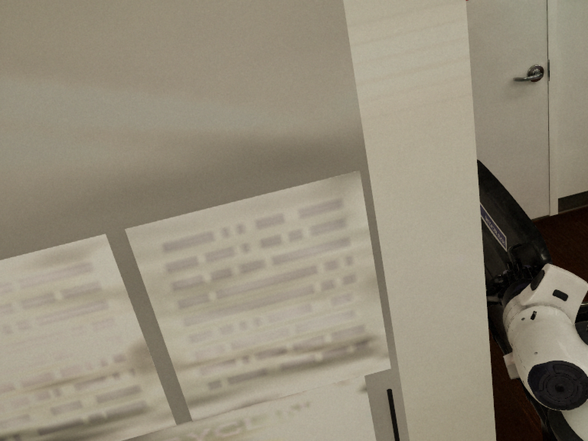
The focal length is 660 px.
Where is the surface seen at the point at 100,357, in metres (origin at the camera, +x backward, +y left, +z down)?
(-0.733, 0.216, 0.153)

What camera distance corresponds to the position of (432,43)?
649 mm

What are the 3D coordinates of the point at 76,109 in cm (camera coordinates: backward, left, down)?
(-61.3, 20.3, -10.4)

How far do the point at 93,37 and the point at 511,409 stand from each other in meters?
2.56

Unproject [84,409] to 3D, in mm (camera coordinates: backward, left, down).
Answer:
(-759, 242, 218)

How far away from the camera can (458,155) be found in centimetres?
70.7

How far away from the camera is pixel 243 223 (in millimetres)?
692

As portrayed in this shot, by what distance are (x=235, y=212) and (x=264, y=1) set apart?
0.695ft

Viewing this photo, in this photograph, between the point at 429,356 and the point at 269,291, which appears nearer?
the point at 269,291

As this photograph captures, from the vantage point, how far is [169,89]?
2.034ft

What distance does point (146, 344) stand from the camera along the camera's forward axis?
73.7cm

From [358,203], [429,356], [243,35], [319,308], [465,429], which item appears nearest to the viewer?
[243,35]

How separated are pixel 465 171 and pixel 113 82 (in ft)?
1.24

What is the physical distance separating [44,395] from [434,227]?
1.569ft

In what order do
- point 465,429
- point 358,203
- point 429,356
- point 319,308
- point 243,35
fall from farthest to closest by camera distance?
point 465,429, point 429,356, point 319,308, point 358,203, point 243,35

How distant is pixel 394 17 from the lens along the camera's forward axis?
0.63 meters

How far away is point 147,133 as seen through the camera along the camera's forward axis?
0.64 metres

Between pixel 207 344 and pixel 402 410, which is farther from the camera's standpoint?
pixel 402 410

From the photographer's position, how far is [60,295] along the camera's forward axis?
69.1cm

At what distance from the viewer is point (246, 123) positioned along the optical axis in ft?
2.12

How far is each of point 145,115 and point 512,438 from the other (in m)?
2.39

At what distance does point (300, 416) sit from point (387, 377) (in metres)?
0.12
